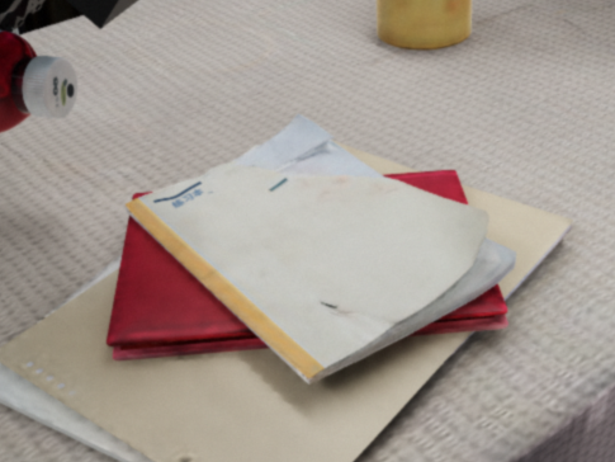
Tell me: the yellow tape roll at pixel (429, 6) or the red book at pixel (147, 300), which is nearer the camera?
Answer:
the red book
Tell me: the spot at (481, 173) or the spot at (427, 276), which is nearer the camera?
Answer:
the spot at (427, 276)
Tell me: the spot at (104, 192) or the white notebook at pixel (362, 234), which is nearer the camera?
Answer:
the white notebook at pixel (362, 234)
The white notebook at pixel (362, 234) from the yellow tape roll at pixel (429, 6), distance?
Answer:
356 millimeters
